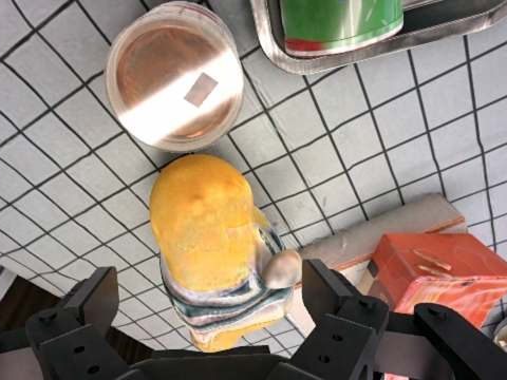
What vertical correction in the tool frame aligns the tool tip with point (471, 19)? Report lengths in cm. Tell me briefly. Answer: Just 14.3 centimeters up.
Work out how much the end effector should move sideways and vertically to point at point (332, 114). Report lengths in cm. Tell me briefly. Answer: 10.4 centimeters to the right and 8.5 centimeters up to line up with point (332, 114).
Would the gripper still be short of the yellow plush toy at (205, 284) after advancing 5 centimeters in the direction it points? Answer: Yes.
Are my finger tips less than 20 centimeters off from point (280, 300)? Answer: Yes.
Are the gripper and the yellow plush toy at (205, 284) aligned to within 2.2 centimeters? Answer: No.
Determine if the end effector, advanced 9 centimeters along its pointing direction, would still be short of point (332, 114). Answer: Yes.
